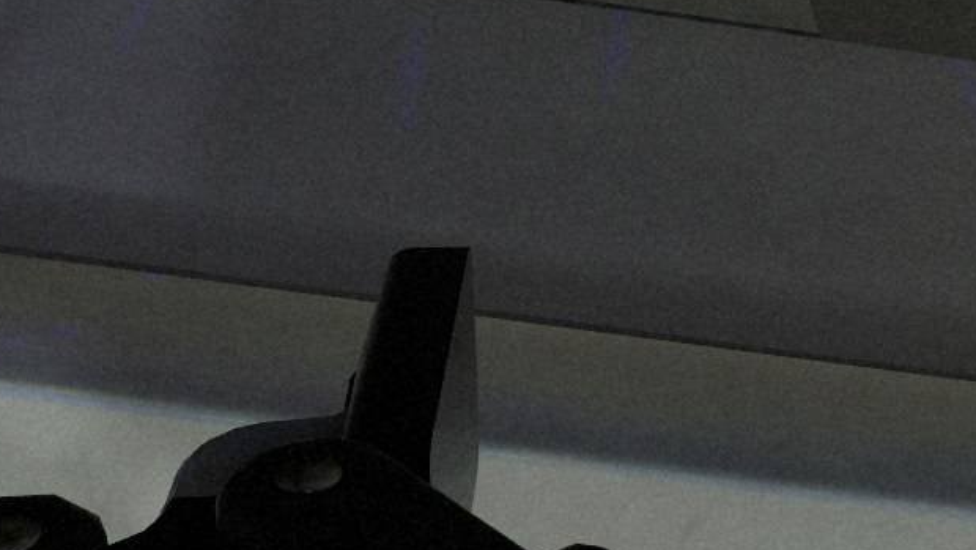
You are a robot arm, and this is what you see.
Along the camera's viewing axis, the spot at (183, 156) is 14.6 in out.
The lateral shift required before the jaws line up with the spot at (183, 156) is 4.8 in to the left.
Centering the tool tip on the spot at (93, 166) calls for a sideways translation of 5.4 in to the left.
The spot at (93, 166) appears at a camera distance of 14.3 in.
